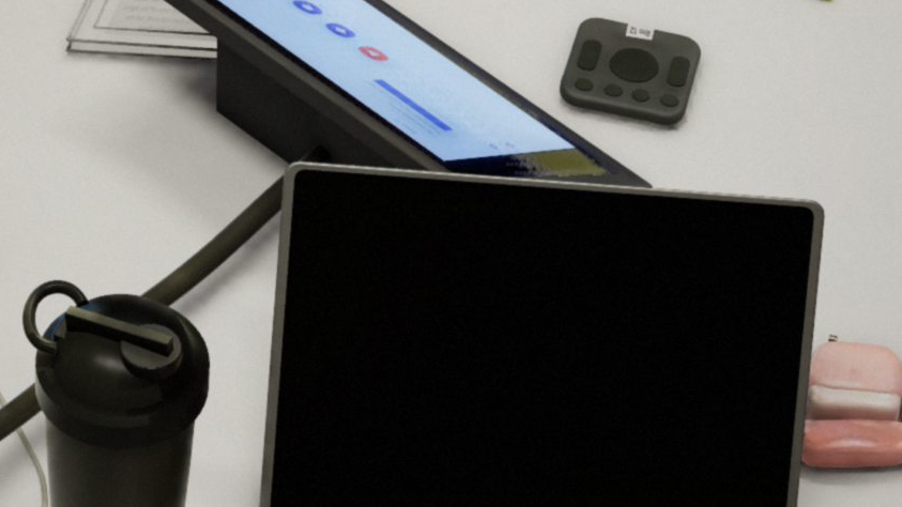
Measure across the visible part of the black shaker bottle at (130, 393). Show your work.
Actual size ≈ 8.9 cm
Opposite edges: (36, 393), (207, 393)
Apparent size = 207 - 36 = 171 px
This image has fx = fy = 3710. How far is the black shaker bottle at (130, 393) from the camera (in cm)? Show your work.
Depth = focal length · actual size / apparent size = 3710 · 8.9 / 171 = 193.1 cm
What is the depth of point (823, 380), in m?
2.223
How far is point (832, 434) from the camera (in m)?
2.202
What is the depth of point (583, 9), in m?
2.496
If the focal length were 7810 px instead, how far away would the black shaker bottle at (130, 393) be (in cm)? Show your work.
Depth = focal length · actual size / apparent size = 7810 · 8.9 / 171 = 406.5 cm
